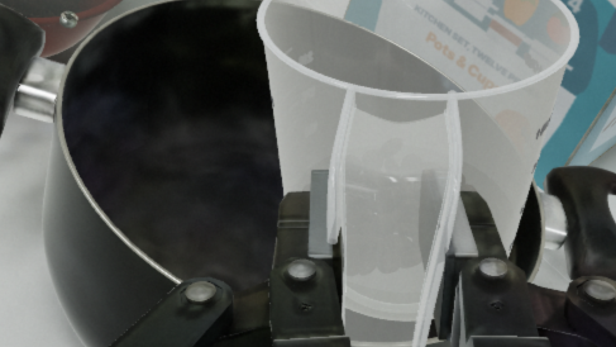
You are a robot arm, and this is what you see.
(1) Length of the straight line joining the surface at x=583, y=199 and the surface at x=590, y=95?
Solution: 17.3cm
(2) dist the surface at x=458, y=317 to the surface at x=194, y=264?
Solution: 30.7cm
(3) What distance is the surface at x=590, y=95 from the camera at?
Solution: 56.6cm
(4) Please tell me the depth of the surface at x=458, y=317 as seen from the camera.
Solution: 15.2cm
(5) Can you estimate how far the surface at x=151, y=201 is from the surface at x=148, y=18?
Solution: 10.7cm
(6) How far into the scene is the surface at x=148, y=18, counting from the camera?
Solution: 43.4cm
(7) Camera distance of the surface at x=583, y=199?
Solution: 41.7cm
